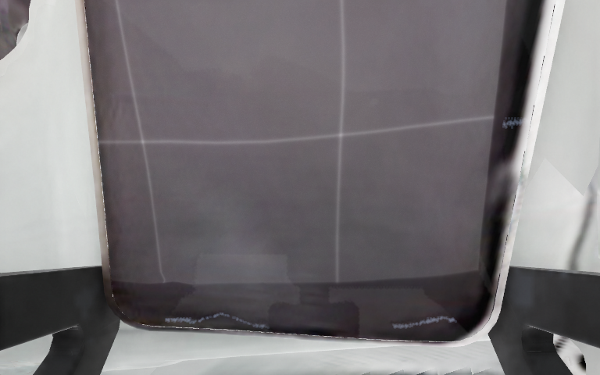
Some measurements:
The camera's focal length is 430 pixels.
The distance from the camera to the point at x=472, y=246 is 7.8 centimetres.
The distance between the lens and the point at x=499, y=243 is 7.7 centimetres.
From the lens, the point at x=187, y=73 is about 7.0 centimetres away.
